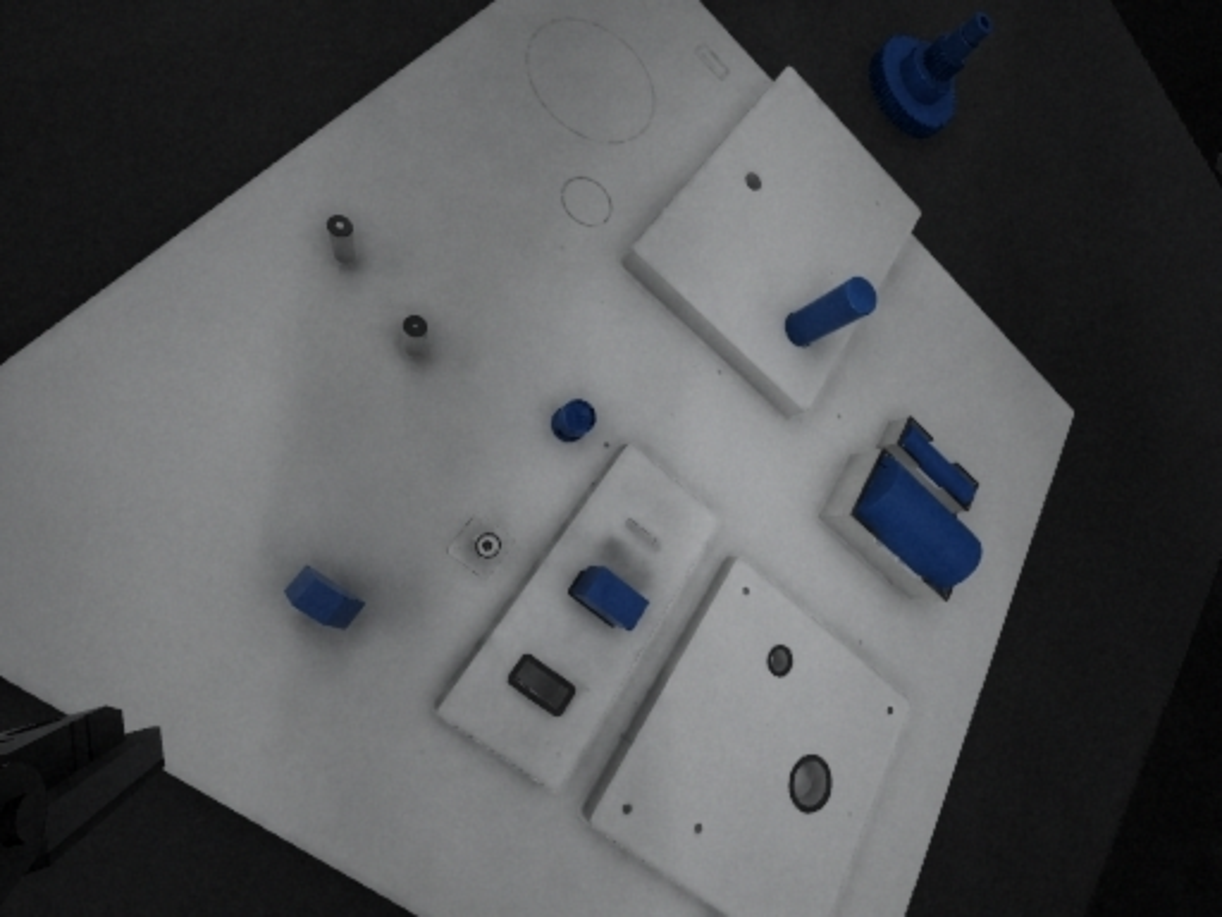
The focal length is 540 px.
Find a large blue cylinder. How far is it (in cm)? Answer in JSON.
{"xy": [932, 555], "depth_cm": 23.4}
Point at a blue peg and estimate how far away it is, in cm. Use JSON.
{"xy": [805, 318], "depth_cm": 23.2}
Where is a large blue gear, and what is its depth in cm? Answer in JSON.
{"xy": [924, 111], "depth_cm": 32.5}
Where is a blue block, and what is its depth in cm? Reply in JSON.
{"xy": [311, 591], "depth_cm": 14.9}
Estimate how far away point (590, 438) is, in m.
0.21
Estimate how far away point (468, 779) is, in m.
0.18
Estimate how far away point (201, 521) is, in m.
0.16
